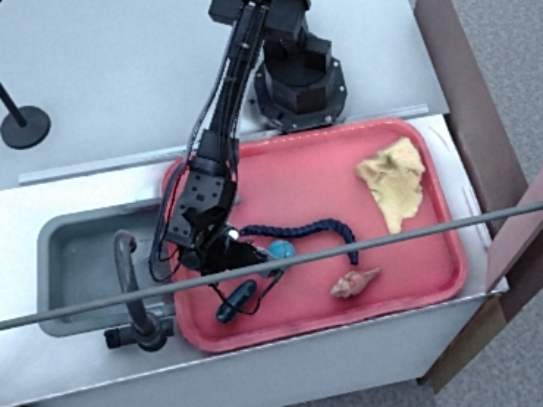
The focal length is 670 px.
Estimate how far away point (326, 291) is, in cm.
94.2
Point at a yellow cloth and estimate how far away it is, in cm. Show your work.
Pixel: (395, 191)
Edges: (380, 149), (416, 211)
Size in the image = √((416 - 380)² + (211 - 149)²) = 72 px
Real size ≈ 10.6 cm
Depth = focal length · real size / size in the image = 670 · 10.6 / 72 = 98.6 cm
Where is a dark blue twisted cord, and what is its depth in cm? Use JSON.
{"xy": [330, 225], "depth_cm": 97.9}
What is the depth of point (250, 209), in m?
1.007
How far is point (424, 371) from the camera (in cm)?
145.2
